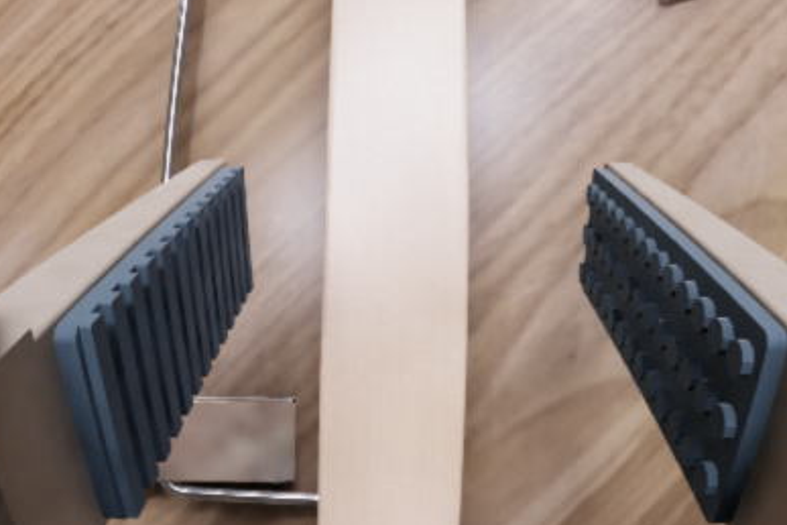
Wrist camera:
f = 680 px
Operator: Estimate the sideways and vertical offset of the wooden hanger bar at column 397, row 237 from the gripper's line of sight. [m] Number only. Positive means right and up.
Robot: [-0.003, -0.012]
Operator: how much further does the gripper need to advance to be level with the wooden hanger bar
[m] Number only.
Robot: 0.028
